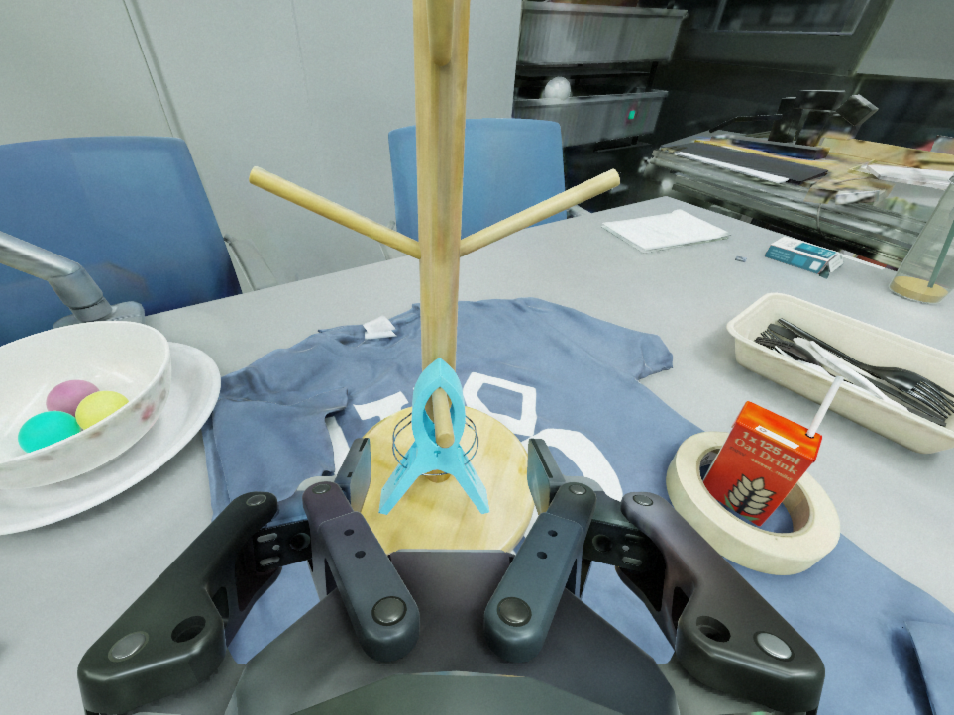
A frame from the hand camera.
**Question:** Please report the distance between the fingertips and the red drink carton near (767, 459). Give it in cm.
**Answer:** About 26.3 centimetres

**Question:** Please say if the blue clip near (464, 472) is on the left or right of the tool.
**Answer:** Right

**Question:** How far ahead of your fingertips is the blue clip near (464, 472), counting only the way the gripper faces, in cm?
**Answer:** About 8.0 centimetres

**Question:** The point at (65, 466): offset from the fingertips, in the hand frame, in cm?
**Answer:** 28.8 centimetres to the left, 6.9 centimetres down, 11.0 centimetres forward

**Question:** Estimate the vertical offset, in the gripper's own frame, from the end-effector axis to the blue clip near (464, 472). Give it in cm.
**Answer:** 5.7 centimetres down

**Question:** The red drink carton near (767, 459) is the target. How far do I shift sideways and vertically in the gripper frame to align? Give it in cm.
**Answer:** 23.4 centimetres to the right, 6.0 centimetres down

